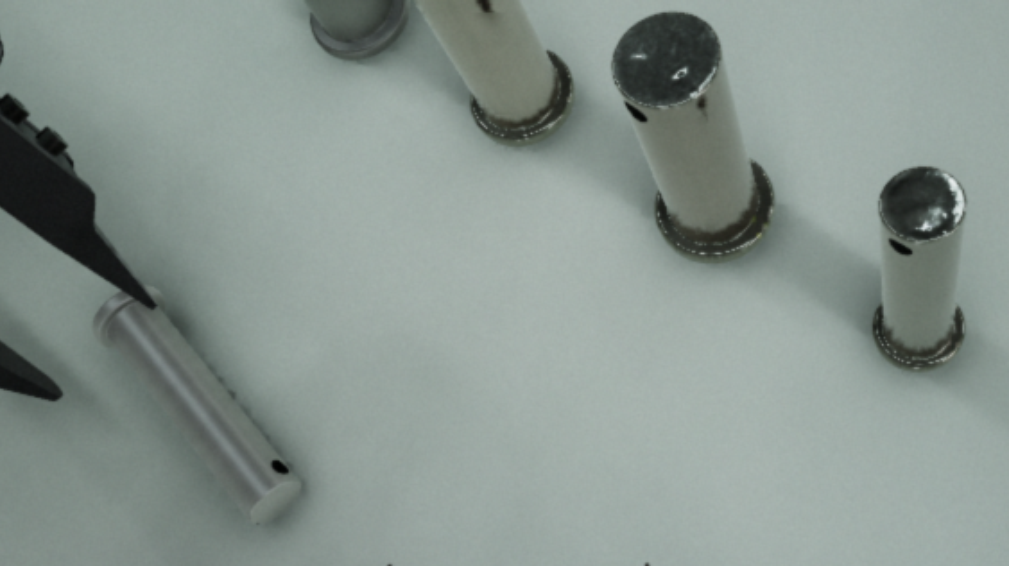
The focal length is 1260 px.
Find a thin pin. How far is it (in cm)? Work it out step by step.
Location: (203, 402)
Endpoints: (113, 296), (277, 515)
Size in the image = √((277 - 113)² + (515 - 296)²) = 274 px
True size ≈ 6.5 cm
Distance = focal length · true size / size in the image = 1260 · 6.5 / 274 = 29.9 cm
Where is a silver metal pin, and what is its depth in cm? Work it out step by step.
Location: (698, 101)
Endpoints: (644, 153), (739, 122)
Size in the image = √((739 - 644)² + (153 - 122)²) = 100 px
True size ≈ 1.9 cm
Distance = focal length · true size / size in the image = 1260 · 1.9 / 100 = 23.9 cm
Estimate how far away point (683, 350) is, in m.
0.271
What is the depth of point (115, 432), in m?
0.302
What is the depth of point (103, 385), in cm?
30.7
